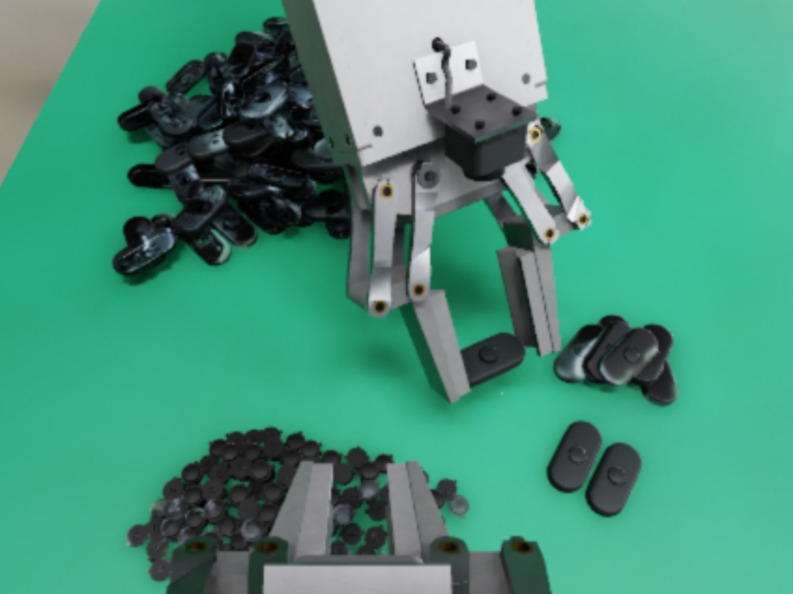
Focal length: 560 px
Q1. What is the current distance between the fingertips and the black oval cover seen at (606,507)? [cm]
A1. ~16.8 cm

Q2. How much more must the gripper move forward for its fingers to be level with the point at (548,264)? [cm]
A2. ~7.7 cm

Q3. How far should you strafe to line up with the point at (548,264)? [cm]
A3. 9.2 cm right

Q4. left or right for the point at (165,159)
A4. left

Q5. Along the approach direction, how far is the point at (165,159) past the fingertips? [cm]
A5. ~23.1 cm

